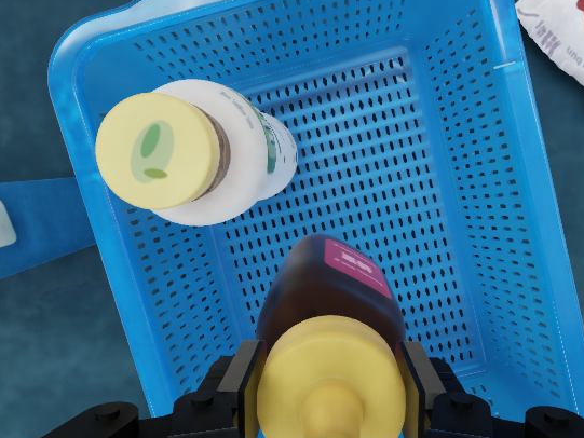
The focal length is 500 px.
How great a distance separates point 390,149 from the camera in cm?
38.2

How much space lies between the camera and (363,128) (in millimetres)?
382

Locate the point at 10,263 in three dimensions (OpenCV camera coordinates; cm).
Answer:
(-15.9, 2.5, 29.2)

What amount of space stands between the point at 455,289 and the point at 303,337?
288 mm

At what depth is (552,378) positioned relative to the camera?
0.309m

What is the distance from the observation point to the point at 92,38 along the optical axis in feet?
0.955

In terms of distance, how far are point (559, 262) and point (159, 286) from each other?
0.813 ft

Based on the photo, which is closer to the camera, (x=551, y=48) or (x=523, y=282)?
(x=523, y=282)

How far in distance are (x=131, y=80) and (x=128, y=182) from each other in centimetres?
18.9

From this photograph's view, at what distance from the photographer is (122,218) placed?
1.013ft

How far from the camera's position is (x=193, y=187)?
6.80 inches

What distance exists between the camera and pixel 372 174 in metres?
0.385

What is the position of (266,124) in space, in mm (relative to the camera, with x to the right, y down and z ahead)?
(-12, -44, 230)

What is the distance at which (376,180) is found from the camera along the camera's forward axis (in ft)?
1.265

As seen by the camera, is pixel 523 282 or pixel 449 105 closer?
pixel 523 282

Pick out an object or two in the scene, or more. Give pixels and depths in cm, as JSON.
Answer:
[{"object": "blue basket", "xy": [104, 43], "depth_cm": 29.6}]

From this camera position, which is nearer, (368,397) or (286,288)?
(368,397)

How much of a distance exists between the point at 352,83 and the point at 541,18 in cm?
14.4
